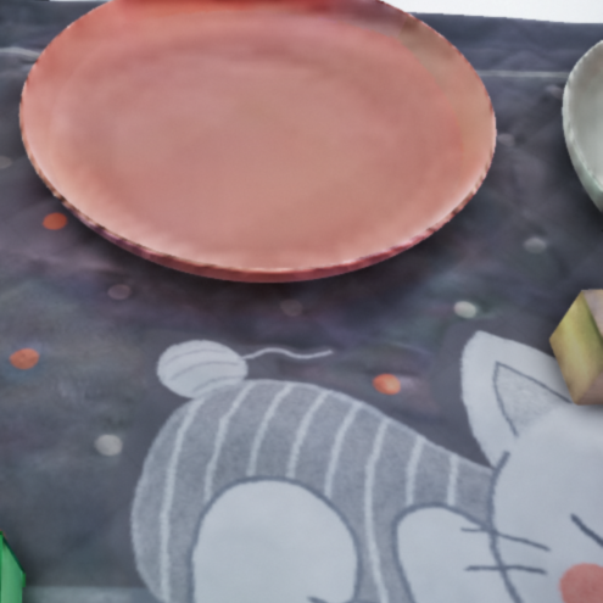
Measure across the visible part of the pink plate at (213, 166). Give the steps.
Actual span ≈ 19.8 cm
Opposite edges: (20, 128), (495, 128)
Span in the image = 495 - 20 = 475 px
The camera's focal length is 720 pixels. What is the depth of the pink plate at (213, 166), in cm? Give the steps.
Depth = focal length × actual span / span in the image = 720 × 19.8 / 475 = 30.0 cm
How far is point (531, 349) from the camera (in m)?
0.264
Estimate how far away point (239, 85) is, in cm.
34.9
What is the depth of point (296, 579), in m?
0.213
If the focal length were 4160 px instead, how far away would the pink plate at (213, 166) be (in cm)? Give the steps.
Depth = focal length × actual span / span in the image = 4160 × 19.8 / 475 = 173.4 cm
